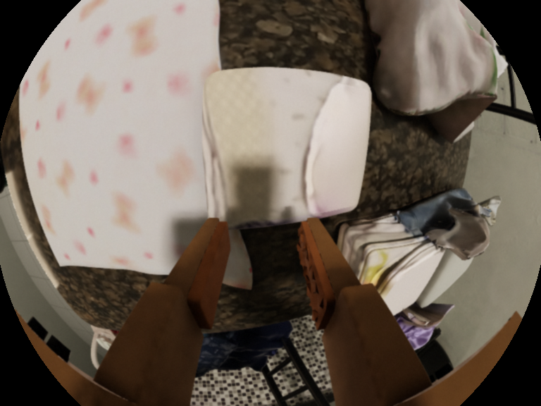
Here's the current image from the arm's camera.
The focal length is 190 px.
- The chair seen at (307, 376) closer than the spot at (144, 29)?
- no
- What depth does the camera see the folded white cloth seen at (262, 168) at?
- 10.3 cm
- Check if the spot at (310, 84) is closer to camera than the folded blue garment seen at (427, 222).
- yes
- Is the spot at (337, 70) out past 30 cm from the camera?
- no
- How far does the spot at (347, 89) lie from the point of view of this shot?
- 9.6 cm
